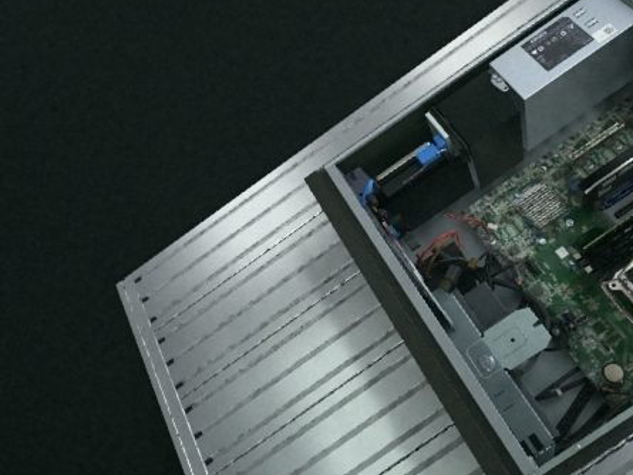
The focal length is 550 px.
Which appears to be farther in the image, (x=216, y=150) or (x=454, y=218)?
(x=216, y=150)

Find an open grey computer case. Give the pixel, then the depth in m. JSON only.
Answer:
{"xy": [515, 347], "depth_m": 0.577}

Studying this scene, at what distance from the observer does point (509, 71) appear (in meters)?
0.627

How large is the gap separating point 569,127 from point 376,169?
0.280 metres

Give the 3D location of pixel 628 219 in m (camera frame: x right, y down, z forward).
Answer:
(0.373, -0.021, 0.624)

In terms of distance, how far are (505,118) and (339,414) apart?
0.437m

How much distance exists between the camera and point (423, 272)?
70.7cm

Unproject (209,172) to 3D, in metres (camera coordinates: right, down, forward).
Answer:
(-0.378, -0.234, 1.981)

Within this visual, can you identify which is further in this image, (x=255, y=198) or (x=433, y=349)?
(x=255, y=198)

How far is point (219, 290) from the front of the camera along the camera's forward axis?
87.3 cm

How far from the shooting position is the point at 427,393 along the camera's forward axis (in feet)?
2.311

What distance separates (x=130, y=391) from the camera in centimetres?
180.5

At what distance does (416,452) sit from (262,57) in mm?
1715

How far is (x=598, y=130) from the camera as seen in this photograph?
701 mm

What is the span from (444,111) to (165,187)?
1558mm

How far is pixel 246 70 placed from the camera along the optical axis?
2.080 m

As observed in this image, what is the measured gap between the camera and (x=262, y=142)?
6.356 ft

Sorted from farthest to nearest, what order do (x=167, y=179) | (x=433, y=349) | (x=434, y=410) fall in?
1. (x=167, y=179)
2. (x=434, y=410)
3. (x=433, y=349)
